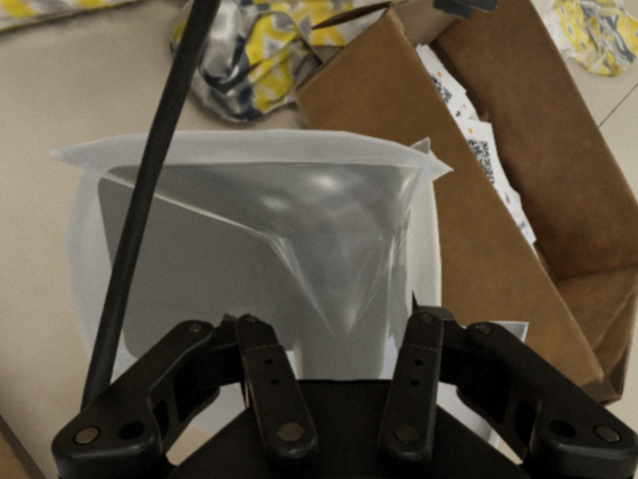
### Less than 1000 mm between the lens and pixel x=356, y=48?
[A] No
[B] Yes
[B] Yes

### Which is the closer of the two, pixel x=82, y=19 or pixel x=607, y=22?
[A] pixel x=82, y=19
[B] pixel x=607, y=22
[A] pixel x=82, y=19

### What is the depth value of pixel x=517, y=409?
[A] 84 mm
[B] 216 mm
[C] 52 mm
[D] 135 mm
[D] 135 mm

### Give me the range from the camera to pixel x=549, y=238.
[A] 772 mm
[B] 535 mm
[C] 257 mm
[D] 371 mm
[A] 772 mm

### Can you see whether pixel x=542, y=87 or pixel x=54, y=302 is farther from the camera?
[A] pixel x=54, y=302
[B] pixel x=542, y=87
[B] pixel x=542, y=87

